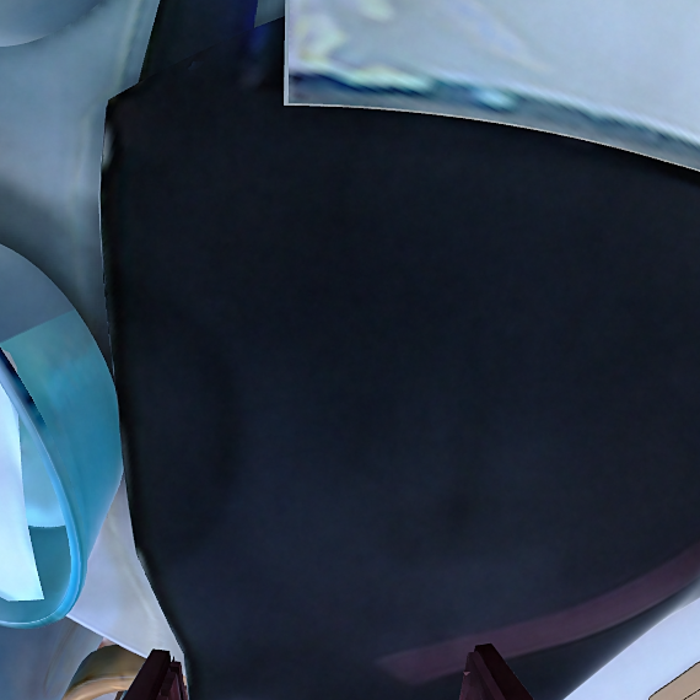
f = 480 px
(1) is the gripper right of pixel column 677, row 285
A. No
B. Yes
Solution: A
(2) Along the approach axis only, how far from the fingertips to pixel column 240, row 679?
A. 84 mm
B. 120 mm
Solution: A
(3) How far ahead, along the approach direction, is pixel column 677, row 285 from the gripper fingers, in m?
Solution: 0.025 m
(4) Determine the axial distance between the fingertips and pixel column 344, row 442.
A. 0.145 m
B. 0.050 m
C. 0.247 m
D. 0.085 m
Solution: B
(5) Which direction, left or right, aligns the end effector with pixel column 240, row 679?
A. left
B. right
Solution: A
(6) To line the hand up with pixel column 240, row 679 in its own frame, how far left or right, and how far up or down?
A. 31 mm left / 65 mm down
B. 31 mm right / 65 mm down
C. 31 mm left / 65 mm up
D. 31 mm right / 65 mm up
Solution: A
